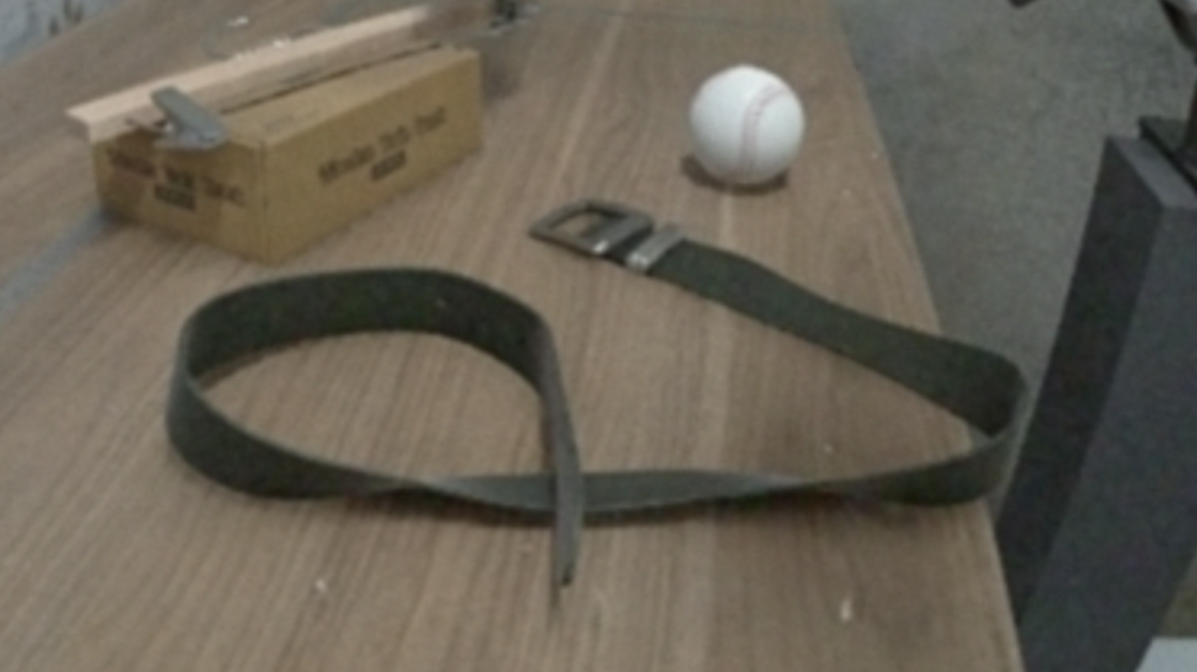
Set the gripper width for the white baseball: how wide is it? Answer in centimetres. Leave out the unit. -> 6.8
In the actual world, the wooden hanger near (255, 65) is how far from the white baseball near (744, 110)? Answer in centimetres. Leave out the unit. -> 28.2
